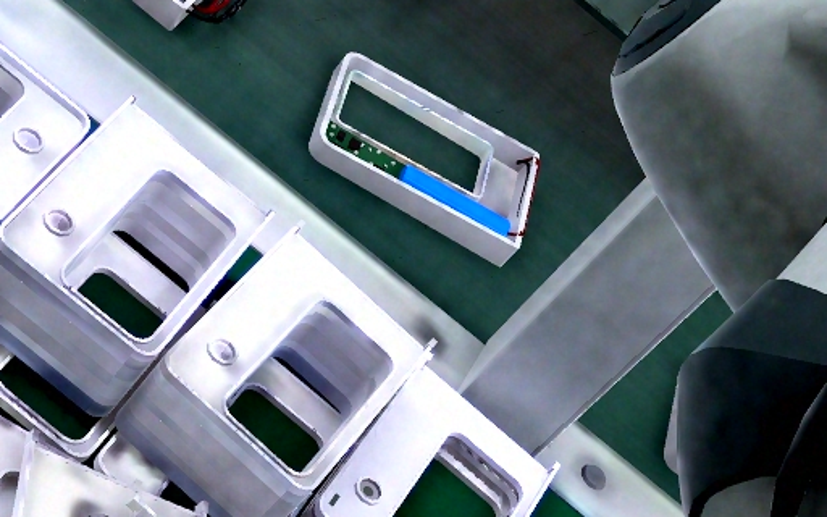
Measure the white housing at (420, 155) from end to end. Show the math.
Actual size ~ 10.0 cm
Opposite edges: (323, 101), (527, 215)
Size in pixels = sqrt((527 - 323)**2 + (215 - 101)**2) = 234 px
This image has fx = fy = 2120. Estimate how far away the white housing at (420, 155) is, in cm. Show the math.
Distance from the camera = focal length * actual size / size in pixels = 2120 * 10.0 / 234 = 90.6 cm
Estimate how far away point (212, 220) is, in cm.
75.7
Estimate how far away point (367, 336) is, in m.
0.757
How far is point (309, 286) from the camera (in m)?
0.757
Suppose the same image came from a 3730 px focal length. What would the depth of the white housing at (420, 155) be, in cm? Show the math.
Distance from the camera = focal length * actual size / size in pixels = 3730 * 10.0 / 234 = 159.4 cm
